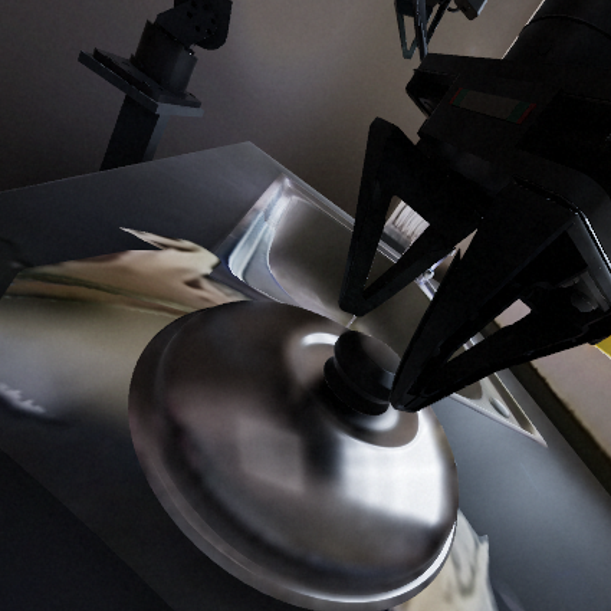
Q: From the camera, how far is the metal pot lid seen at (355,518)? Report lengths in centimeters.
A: 9.4 centimetres
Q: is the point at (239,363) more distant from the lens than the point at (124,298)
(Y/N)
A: N
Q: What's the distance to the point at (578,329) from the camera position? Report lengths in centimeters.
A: 8.0 centimetres
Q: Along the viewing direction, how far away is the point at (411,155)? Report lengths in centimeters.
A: 12.7 centimetres
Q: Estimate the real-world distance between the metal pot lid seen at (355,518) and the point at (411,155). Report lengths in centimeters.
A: 13.4 centimetres
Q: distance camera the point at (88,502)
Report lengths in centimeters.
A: 9.7 centimetres
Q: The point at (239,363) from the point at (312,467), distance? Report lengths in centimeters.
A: 4.7 centimetres
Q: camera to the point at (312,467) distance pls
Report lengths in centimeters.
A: 10.1 centimetres
